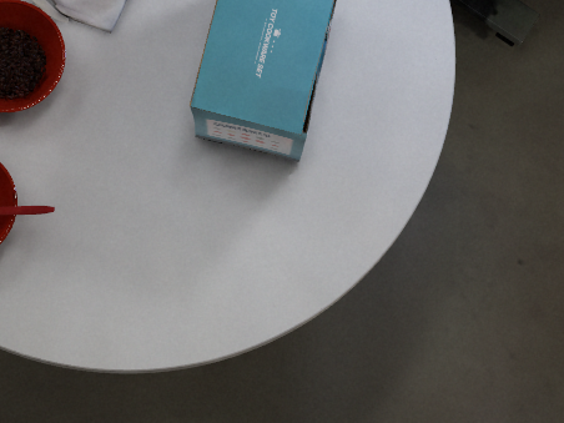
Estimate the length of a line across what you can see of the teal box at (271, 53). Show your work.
Real size ~ 15.4 cm
Edges: (207, 38), (321, 66)
Size in pixels = sqrt((321 - 207)**2 + (66 - 38)**2) = 117 px
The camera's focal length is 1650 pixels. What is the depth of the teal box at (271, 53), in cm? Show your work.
Depth = focal length * real size / size in pixels = 1650 * 15.4 / 117 = 217.2 cm
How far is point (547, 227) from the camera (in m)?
3.047
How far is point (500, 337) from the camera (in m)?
2.992
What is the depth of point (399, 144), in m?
2.306
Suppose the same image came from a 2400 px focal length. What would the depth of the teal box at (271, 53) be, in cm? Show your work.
Depth = focal length * real size / size in pixels = 2400 * 15.4 / 117 = 315.9 cm
